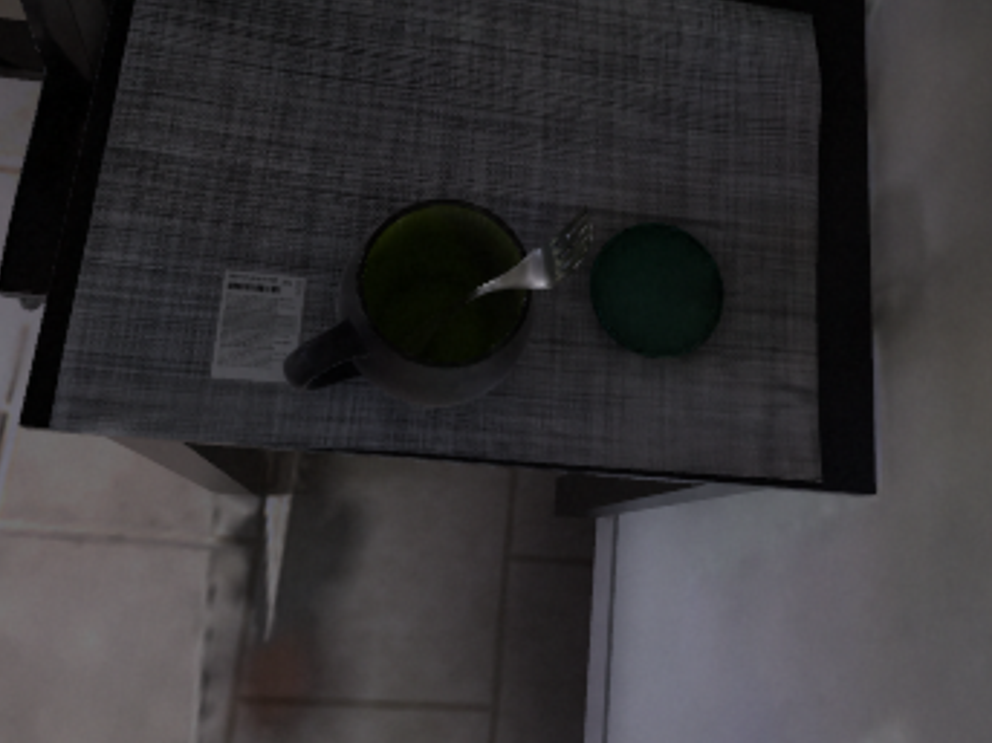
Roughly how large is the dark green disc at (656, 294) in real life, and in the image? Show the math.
Actual size ≈ 8.8 cm
Opposite edges: (656, 223), (656, 357)
Size in pixels = 357 − 223 = 134 px
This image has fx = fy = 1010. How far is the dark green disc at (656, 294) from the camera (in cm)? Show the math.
Depth = focal length × actual size / size in pixels = 1010 × 8.8 / 134 = 66.3 cm
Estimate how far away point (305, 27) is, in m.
0.630
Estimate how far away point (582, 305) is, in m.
0.624
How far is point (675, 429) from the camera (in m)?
0.615
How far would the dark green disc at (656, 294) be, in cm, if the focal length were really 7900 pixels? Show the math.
Depth = focal length × actual size / size in pixels = 7900 × 8.8 / 134 = 518.8 cm
